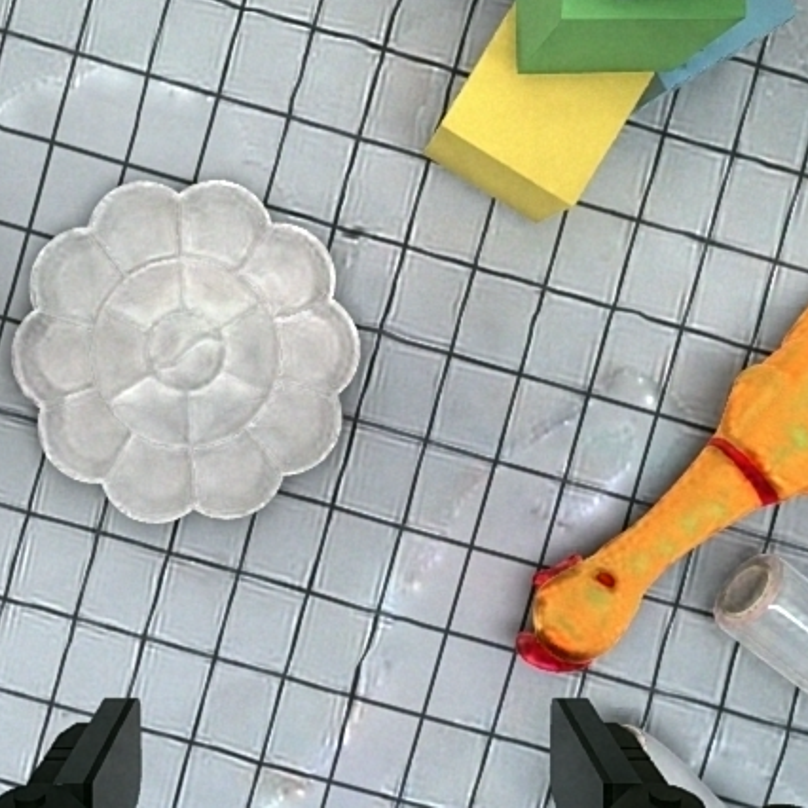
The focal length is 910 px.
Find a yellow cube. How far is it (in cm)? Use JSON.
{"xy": [539, 175], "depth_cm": 40.8}
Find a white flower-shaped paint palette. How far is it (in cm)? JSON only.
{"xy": [118, 346], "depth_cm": 46.9}
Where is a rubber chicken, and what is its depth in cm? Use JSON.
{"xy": [805, 435], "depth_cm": 42.6}
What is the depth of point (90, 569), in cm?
48.0
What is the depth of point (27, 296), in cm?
47.4
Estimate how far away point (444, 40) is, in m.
0.47
